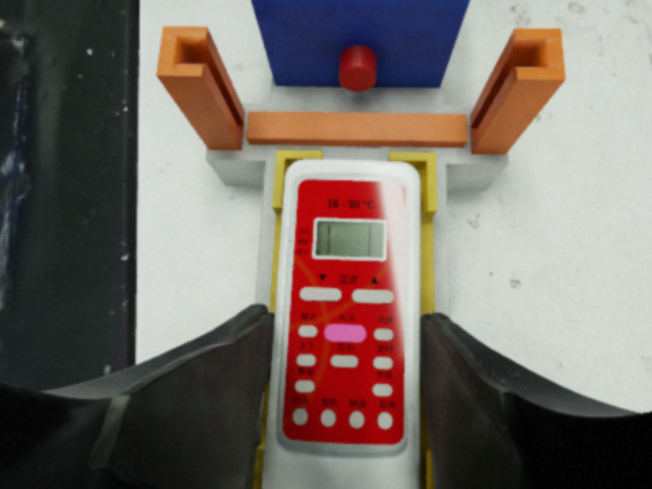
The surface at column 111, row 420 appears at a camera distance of 0.05 metres.
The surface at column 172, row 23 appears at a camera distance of 0.25 metres.
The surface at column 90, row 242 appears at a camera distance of 0.21 metres.
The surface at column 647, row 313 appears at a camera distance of 0.18 metres.
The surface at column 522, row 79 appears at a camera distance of 0.13 metres.
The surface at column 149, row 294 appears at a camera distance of 0.20 metres.
